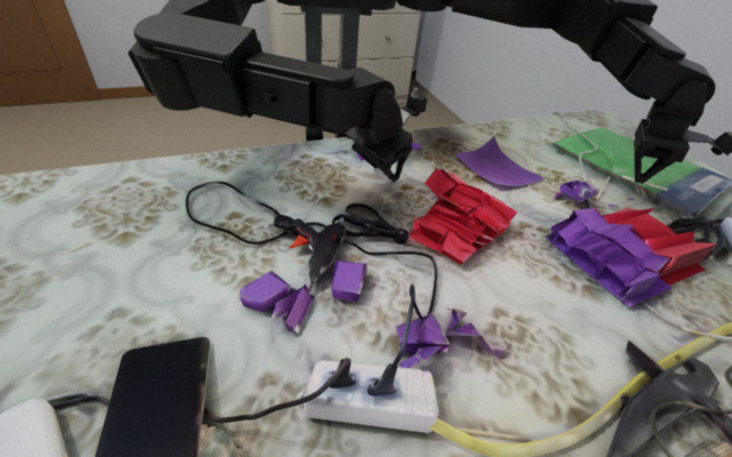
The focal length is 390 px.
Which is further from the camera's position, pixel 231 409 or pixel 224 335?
pixel 224 335

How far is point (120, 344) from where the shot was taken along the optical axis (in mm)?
456

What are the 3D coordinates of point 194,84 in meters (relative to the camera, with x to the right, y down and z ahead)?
(-0.242, -0.205, 0.550)

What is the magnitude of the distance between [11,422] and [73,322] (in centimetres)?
13.5

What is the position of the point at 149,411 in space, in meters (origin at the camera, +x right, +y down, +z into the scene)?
(-0.209, 0.177, 0.375)

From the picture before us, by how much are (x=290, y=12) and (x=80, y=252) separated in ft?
6.712

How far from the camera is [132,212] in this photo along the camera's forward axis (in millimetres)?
628

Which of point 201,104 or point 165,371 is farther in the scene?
point 201,104

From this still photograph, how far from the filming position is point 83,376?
425 mm

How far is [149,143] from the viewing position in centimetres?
217.0

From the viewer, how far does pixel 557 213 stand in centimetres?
71.7

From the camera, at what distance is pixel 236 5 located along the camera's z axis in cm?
68.4

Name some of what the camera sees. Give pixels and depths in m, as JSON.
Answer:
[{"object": "black glue gun", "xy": [323, 246], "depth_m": 0.568}, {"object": "black scissors", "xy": [396, 234], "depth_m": 0.613}, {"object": "black phone", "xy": [153, 417], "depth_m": 0.370}]

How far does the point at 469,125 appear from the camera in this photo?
0.965 m

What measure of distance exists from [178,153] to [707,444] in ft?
7.497

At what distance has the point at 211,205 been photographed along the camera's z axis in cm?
65.8

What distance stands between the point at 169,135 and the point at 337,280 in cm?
213.3

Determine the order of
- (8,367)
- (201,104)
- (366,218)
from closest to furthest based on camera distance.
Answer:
(8,367)
(201,104)
(366,218)
